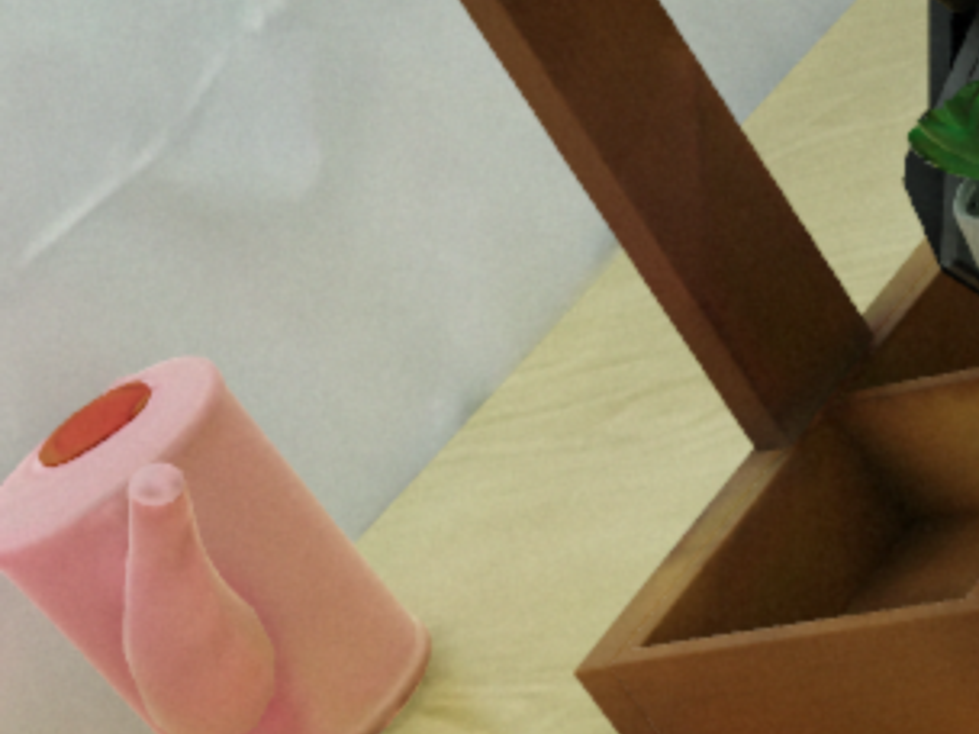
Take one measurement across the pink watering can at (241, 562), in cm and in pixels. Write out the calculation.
True span ≈ 8.6 cm
Edges: (102, 675), (318, 501)
Span in the image = √((318 − 102)² + (675 − 501)²) = 277 px
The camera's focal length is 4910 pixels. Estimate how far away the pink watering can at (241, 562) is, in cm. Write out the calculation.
Depth = focal length × true span ÷ span in the image = 4910 × 8.6 ÷ 277 = 152.4 cm
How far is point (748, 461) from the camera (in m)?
1.417
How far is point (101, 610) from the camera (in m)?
1.503
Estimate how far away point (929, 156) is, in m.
1.394
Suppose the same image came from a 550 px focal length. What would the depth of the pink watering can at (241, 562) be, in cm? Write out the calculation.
Depth = focal length × true span ÷ span in the image = 550 × 8.6 ÷ 277 = 17.1 cm
